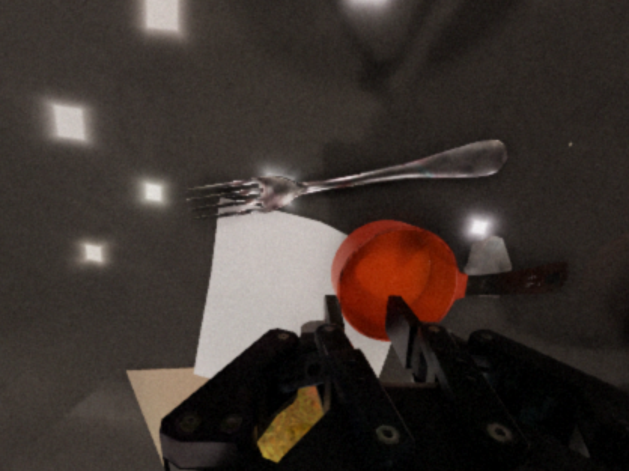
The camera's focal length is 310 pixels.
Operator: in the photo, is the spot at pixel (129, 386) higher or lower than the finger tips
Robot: lower
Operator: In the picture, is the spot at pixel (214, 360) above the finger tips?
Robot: no
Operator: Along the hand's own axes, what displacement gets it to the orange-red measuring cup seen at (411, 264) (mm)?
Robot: right: 42 mm; up: 13 mm; forward: 47 mm
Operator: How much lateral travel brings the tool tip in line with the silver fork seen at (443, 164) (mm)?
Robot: right: 55 mm
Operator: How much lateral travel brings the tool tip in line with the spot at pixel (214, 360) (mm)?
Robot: left: 110 mm
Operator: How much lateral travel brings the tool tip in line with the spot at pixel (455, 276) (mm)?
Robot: right: 59 mm
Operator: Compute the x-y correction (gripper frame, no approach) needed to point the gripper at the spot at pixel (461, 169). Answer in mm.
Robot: right: 66 mm; up: 75 mm
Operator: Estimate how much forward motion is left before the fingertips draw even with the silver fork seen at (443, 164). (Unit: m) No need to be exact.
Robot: 0.05 m
